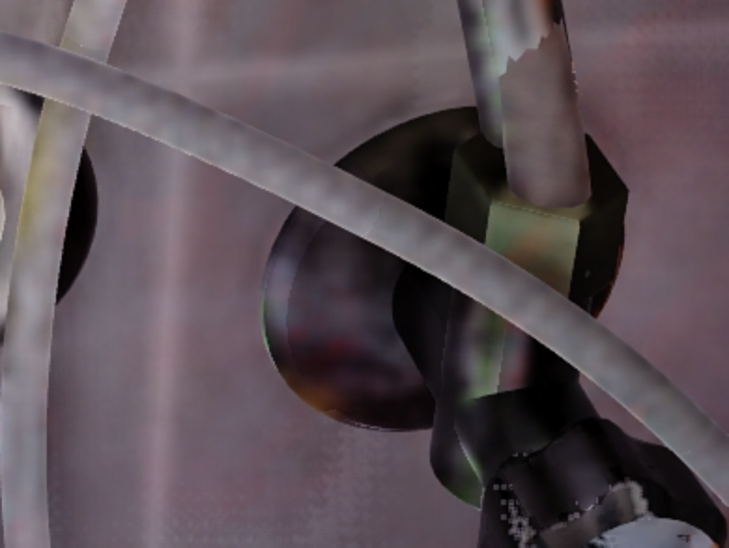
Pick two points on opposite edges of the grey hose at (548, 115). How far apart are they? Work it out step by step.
Physical size ≈ 1.0 cm
Edges: (503, 121), (581, 111)
Apparent size = √((581 - 503)² + (121 - 111)²) = 79 px
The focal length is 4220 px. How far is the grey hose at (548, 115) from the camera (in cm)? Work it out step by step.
Distance from the camera = focal length · physical size / apparent size = 4220 · 1.0 / 79 = 53.4 cm
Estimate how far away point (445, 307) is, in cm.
57.7
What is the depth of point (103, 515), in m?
0.609
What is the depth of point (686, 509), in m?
0.540
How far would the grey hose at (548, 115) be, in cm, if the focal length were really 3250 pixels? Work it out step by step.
Distance from the camera = focal length · physical size / apparent size = 3250 · 1.0 / 79 = 41.1 cm
